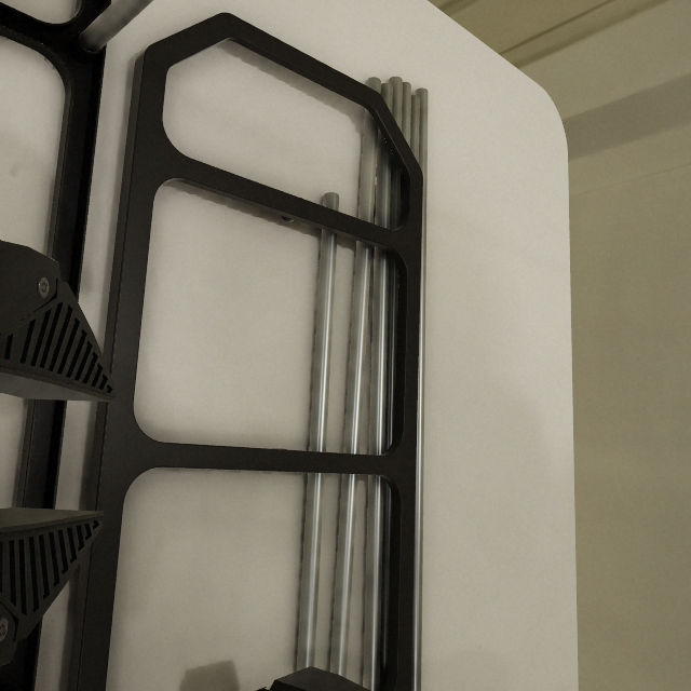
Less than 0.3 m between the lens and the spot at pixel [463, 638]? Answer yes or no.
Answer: no
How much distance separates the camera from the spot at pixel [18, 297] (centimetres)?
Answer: 15.0 cm
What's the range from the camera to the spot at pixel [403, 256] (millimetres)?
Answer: 406 mm
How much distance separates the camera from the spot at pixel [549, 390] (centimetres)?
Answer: 54.8 cm
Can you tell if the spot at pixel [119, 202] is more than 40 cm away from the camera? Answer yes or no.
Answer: no
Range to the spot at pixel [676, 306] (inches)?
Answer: 43.0 in
